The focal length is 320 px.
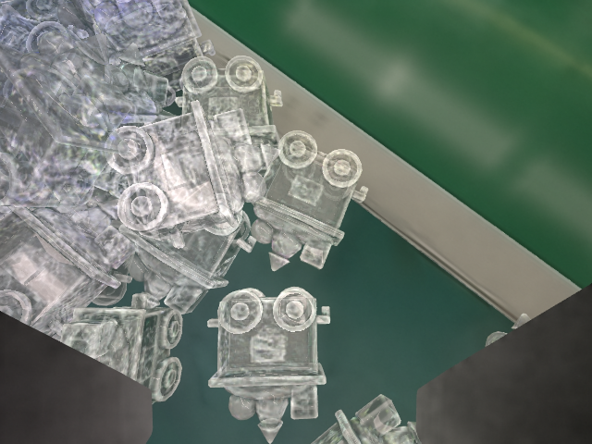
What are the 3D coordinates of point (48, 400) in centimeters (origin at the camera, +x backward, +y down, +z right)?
(-4.9, 2.7, -3.8)

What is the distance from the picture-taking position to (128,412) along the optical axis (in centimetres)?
7.0

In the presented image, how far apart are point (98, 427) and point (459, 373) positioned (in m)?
0.069

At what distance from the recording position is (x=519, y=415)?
0.150 feet

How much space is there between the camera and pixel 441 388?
67 mm

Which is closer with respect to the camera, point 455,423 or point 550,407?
point 550,407

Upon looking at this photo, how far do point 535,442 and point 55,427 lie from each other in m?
0.070

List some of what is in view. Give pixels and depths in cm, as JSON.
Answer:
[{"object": "clear toy car", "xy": [258, 373], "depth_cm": 15.5}]

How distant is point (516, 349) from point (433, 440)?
40 mm

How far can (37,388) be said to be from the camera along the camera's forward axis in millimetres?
47

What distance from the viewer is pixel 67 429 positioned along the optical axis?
5.2 centimetres

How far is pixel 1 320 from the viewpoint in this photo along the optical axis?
4.1 cm

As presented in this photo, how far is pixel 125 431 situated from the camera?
0.069 m

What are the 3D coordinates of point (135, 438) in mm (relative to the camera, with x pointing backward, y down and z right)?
(-73, 50, -37)

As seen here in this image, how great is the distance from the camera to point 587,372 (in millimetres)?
36

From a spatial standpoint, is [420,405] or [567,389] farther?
[420,405]

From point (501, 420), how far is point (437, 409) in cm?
2.2
